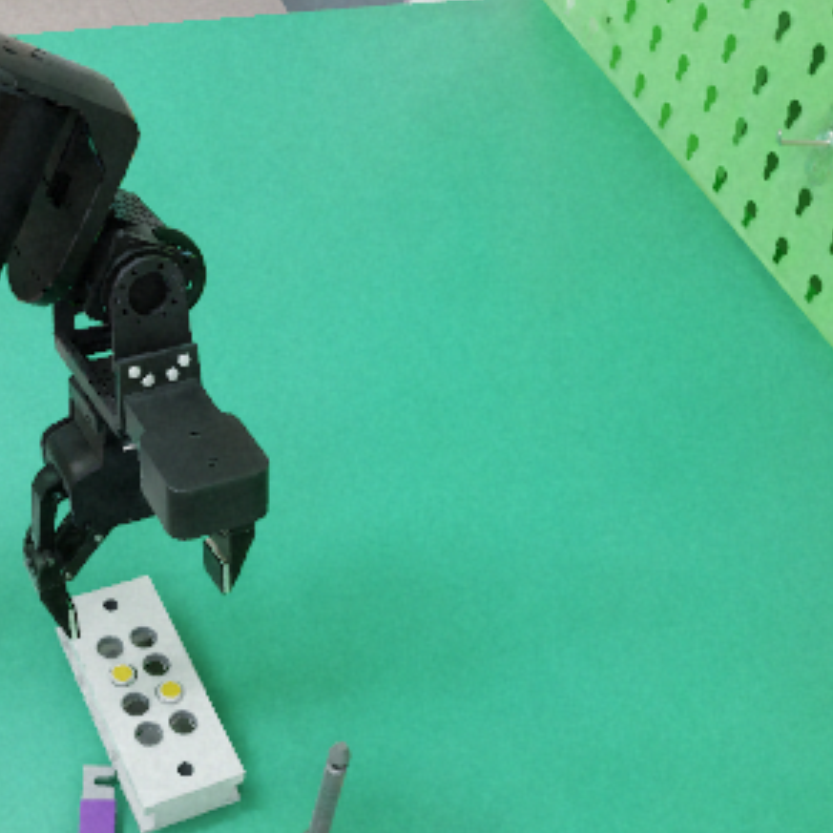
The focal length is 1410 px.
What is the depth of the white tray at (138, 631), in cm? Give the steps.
Real span ≈ 15.1 cm
Edges: (101, 589), (197, 815)
Span in the image = √((197 - 101)² + (815 - 589)²) = 246 px
Depth = focal length × real span / span in the image = 1410 × 15.1 / 246 = 86.5 cm
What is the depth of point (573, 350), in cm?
110.2
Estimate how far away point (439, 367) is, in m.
1.073
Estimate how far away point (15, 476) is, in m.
0.956
